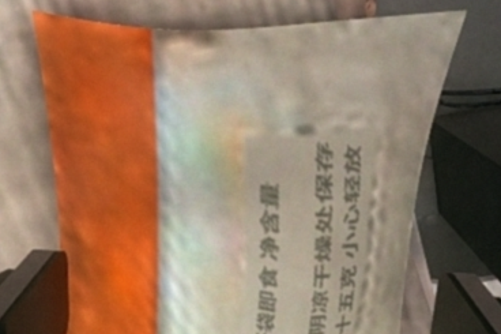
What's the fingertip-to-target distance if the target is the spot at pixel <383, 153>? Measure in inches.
Around 1.8 in

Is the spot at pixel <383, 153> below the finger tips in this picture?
No

